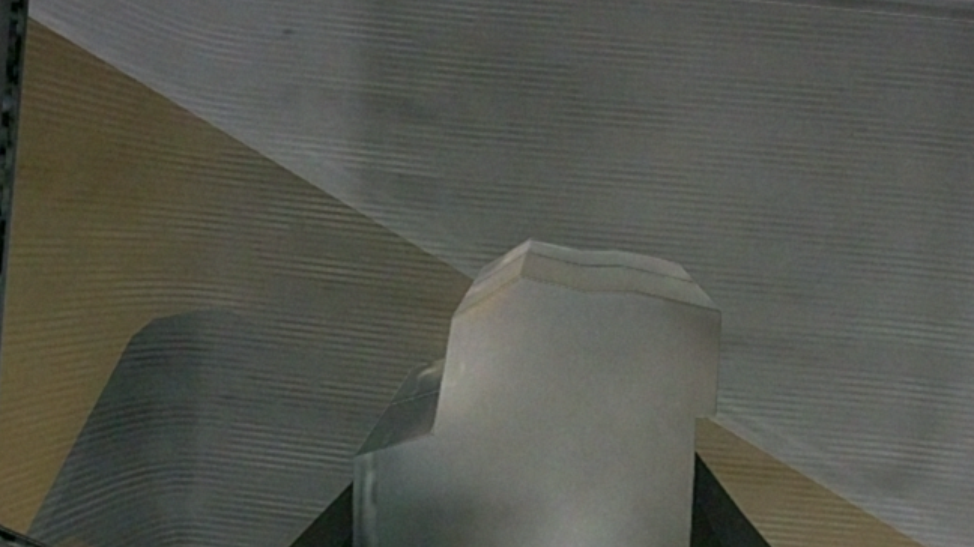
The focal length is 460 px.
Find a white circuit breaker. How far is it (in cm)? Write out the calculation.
Position in the image: (553, 531)
Opposite edges: (353, 457), (694, 462)
Size in pixels = sqrt((694 - 353)^2 + (462 - 457)^2) = 341 px
True size: about 5.2 cm
Distance = focal length * true size / size in pixels = 460 * 5.2 / 341 = 7.0 cm
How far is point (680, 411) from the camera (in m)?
0.071
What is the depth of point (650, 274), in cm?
8.3
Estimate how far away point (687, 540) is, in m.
0.071
